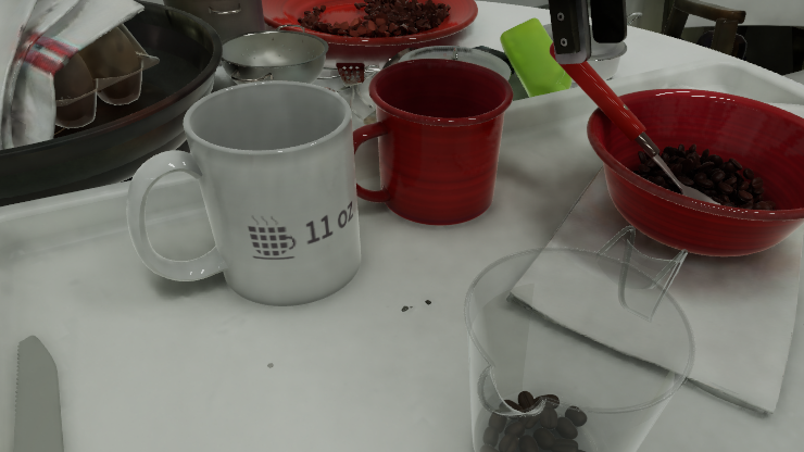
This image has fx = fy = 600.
**Question:** Let me know the depth of the red handled knife at (38, 416). I need it in millimetres. Answer in JSON.
**Answer:** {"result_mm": 266}

**Question:** How wide does the red cup at (421, 172) measure? I need it in millimetres. Answer in JSON.
**Answer:** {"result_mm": 88}

**Question:** Is the white mug at (258, 160)'s width under 60 millimeters? Answer in JSON.
**Answer:** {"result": false}

**Question:** Please tell me the depth of the red cup at (421, 172) as seen from the camera. I need it in millimetres. Answer in JSON.
**Answer:** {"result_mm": 370}

